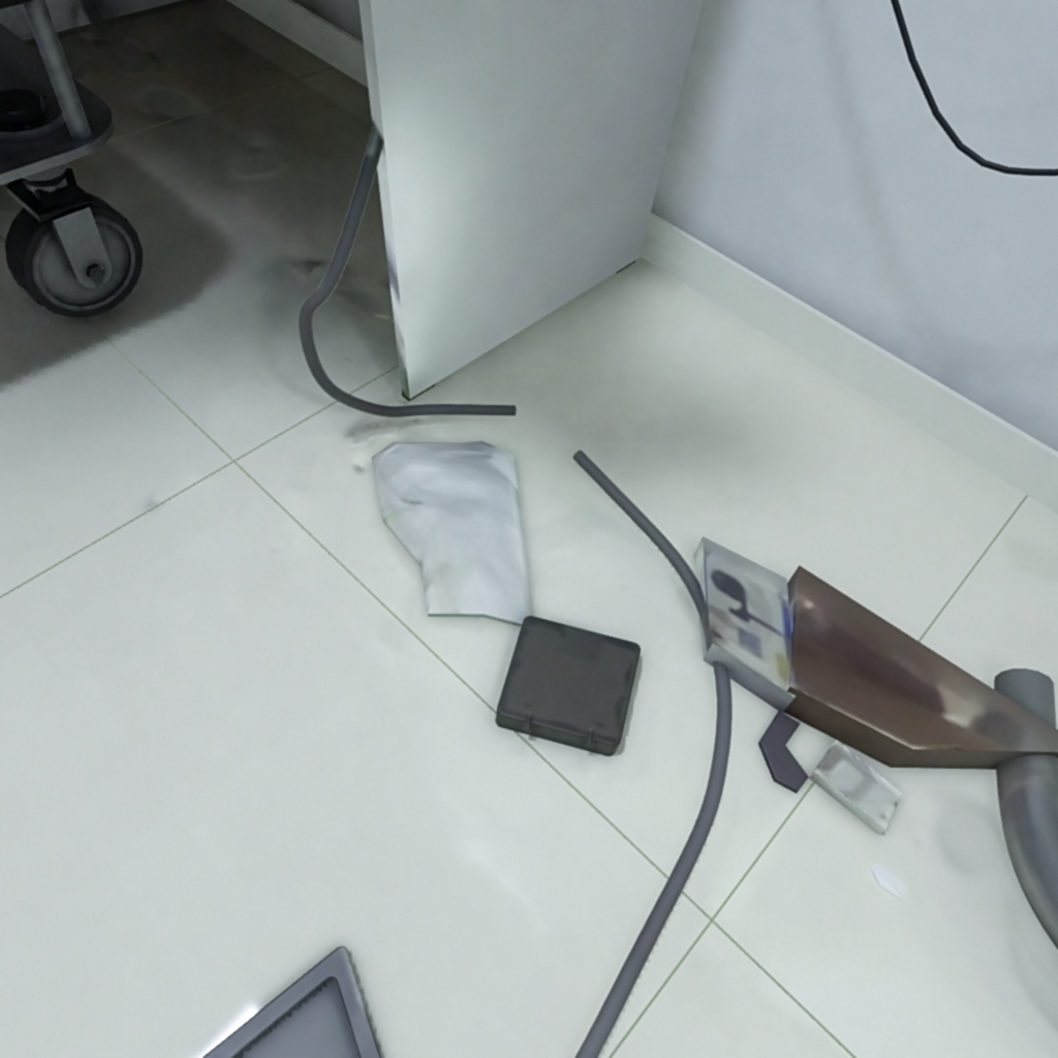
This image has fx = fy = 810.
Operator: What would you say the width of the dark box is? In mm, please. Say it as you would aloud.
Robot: one hundred twenty-one millimetres
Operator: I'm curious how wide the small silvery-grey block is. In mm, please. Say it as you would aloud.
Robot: forty-six millimetres
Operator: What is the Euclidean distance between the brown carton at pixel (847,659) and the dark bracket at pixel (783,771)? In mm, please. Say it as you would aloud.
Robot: one hundred thirty millimetres
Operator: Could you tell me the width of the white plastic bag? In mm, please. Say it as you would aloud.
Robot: one hundred thirty-eight millimetres
